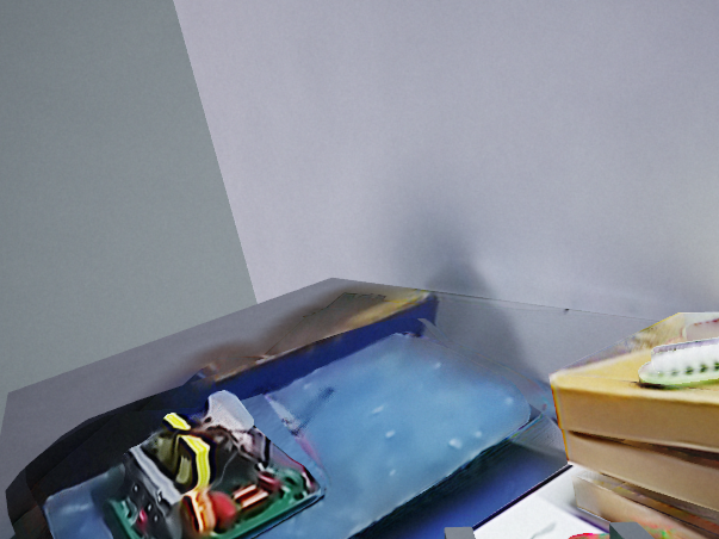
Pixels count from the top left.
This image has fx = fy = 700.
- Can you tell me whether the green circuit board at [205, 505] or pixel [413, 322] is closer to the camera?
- the green circuit board at [205, 505]
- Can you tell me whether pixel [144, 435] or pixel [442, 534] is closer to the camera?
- pixel [442, 534]
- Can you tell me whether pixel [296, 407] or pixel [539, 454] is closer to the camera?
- pixel [539, 454]
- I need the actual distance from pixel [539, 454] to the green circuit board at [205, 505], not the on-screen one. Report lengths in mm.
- 366 mm
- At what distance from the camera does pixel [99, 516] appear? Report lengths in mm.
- 716 mm
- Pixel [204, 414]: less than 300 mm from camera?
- no
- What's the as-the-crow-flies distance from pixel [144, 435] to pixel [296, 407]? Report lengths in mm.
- 195 mm
